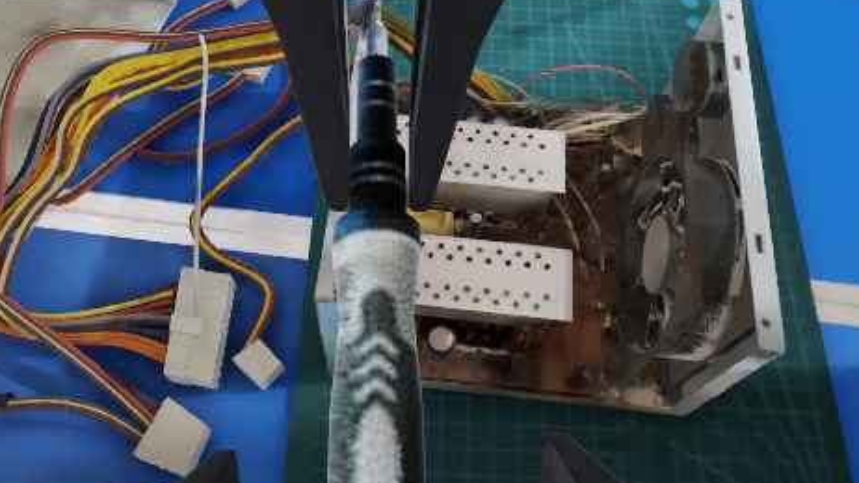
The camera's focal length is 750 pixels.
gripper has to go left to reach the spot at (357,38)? yes
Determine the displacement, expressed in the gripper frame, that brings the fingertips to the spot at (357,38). It's 1.3 centimeters left, 2.4 centimeters up and 20.2 centimeters forward.
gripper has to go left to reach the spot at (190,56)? yes
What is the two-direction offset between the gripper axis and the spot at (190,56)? The in-plane displacement from the gripper axis to the spot at (190,56) amounts to 8.2 centimeters left and 1.3 centimeters up.
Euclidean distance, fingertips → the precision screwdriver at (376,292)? 2.9 centimeters from the fingertips.
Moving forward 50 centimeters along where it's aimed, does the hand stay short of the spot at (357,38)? no
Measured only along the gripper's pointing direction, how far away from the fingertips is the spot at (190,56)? About 22.3 centimeters, forward only.
